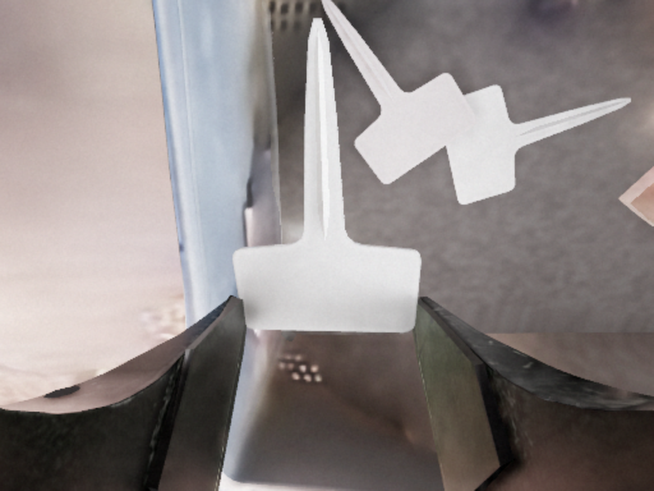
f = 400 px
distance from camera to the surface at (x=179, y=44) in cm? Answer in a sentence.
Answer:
The depth is 15.2 centimetres.
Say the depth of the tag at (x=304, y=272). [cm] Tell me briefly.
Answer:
Approximately 13.6 centimetres.
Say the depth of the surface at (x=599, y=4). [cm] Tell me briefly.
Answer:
19.8 centimetres from the camera.
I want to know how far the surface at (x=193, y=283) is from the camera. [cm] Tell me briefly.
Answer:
Close to 18.5 centimetres.
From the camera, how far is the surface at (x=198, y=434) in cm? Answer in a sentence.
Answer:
Its depth is about 9.6 centimetres.
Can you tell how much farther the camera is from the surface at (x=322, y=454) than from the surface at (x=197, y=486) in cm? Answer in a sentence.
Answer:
Depth difference is 13.7 centimetres.
